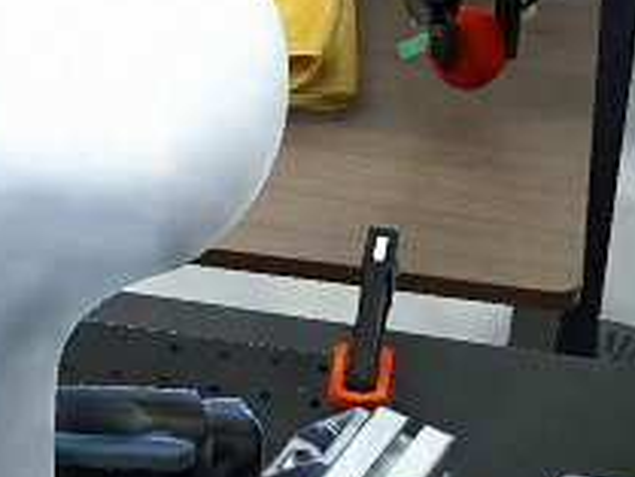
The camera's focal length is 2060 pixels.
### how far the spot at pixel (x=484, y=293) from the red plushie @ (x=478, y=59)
6.4 in.

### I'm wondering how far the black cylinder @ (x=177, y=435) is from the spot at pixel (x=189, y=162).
16.3 in.

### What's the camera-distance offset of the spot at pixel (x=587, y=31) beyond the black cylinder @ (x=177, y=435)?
19.0 in.

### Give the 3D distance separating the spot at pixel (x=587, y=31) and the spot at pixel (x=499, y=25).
5.2 in.

